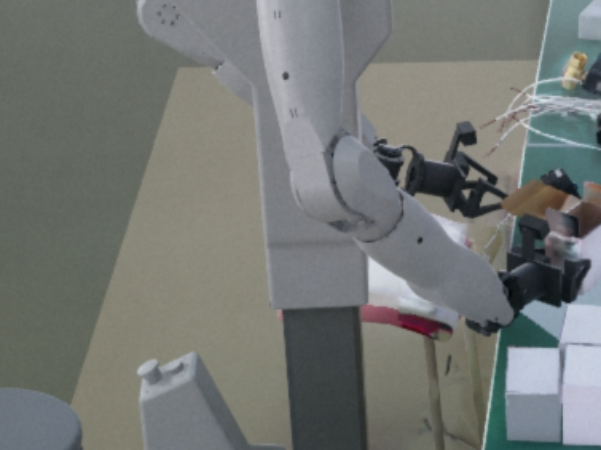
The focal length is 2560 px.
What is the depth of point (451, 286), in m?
3.745
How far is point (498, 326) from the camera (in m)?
3.867
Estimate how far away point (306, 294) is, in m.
4.040
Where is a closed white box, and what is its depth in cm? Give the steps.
Location: (541, 375)
Edges: (505, 394), (560, 394)
Size in the image = 560 - 505 = 55 px
Physical size ≈ 7.9 cm
Depth = focal length * physical size / size in the image = 2560 * 7.9 / 55 = 367.7 cm
